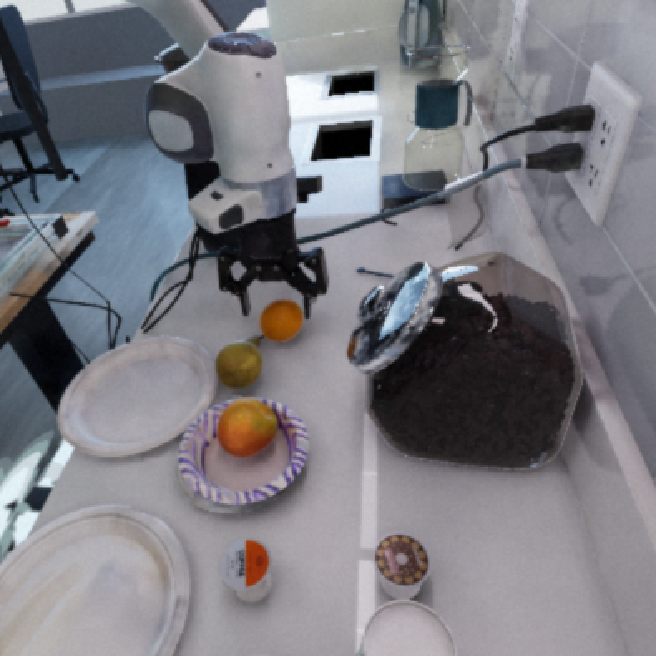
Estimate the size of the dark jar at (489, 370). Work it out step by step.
Real size ≈ 21.8 cm
Opposite edges: (430, 459), (551, 279)
Apparent size = √((551 − 430)² + (459 − 279)²) = 217 px
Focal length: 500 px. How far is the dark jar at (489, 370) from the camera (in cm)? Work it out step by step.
Depth = focal length × real size ÷ apparent size = 500 × 21.8 ÷ 217 = 50.2 cm
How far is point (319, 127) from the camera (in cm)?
140.7
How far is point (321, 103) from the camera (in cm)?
154.9
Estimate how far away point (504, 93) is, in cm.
86.3
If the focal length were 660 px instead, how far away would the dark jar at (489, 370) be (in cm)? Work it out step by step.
Depth = focal length × real size ÷ apparent size = 660 × 21.8 ÷ 217 = 66.3 cm
